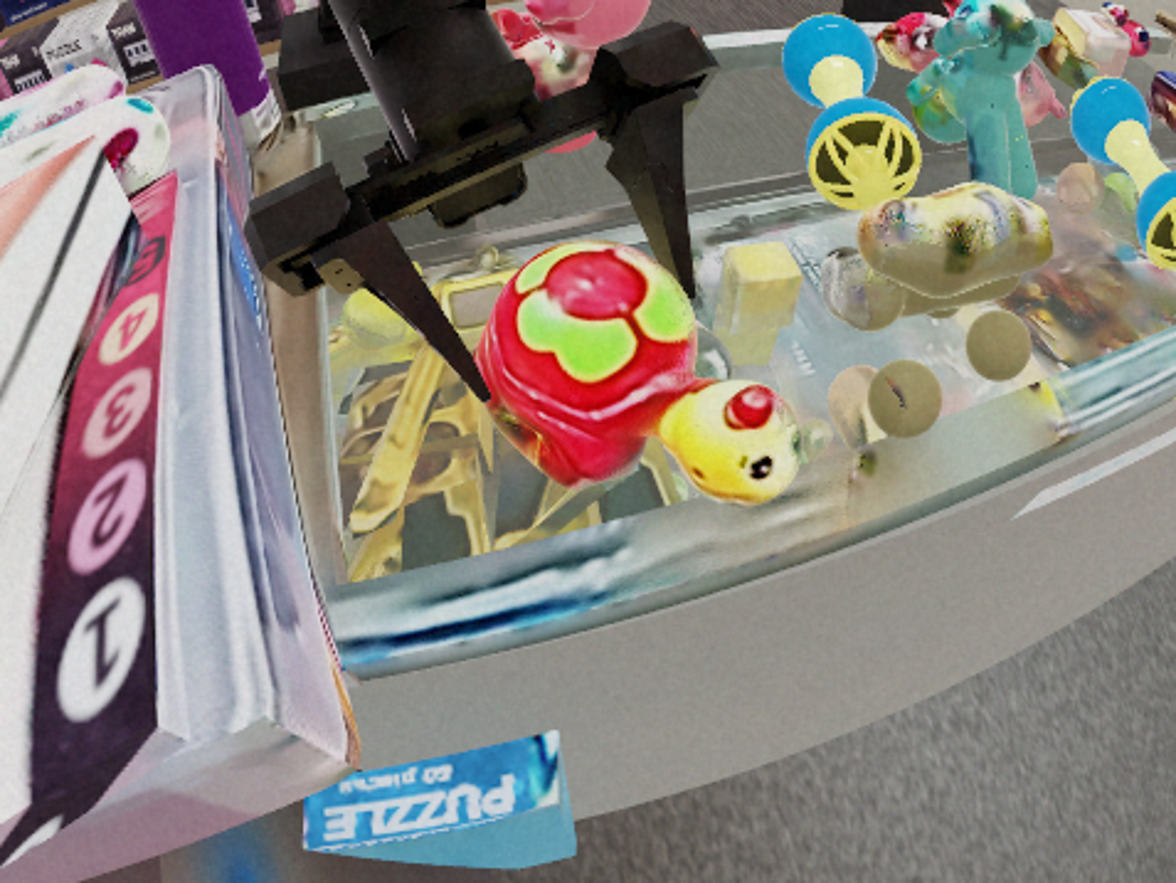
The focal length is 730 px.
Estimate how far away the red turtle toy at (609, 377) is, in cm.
24.9
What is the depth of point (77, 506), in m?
0.164
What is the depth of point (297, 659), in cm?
17.7
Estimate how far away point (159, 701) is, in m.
0.135
